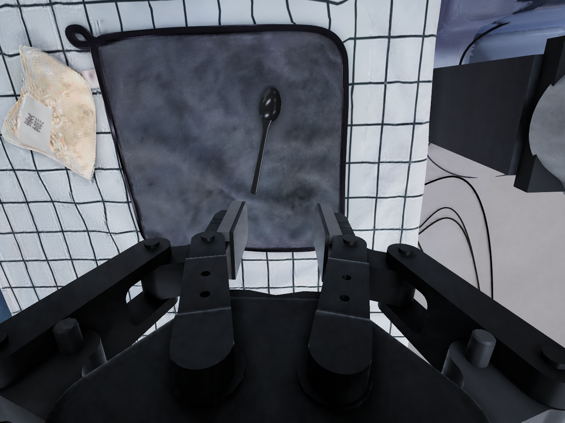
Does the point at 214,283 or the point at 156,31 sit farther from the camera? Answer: the point at 156,31
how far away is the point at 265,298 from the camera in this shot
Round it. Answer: 9 cm
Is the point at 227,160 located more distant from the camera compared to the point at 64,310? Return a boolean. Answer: true
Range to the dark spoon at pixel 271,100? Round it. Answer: 37 cm
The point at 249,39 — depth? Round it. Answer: 35 cm
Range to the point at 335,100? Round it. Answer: 37 cm
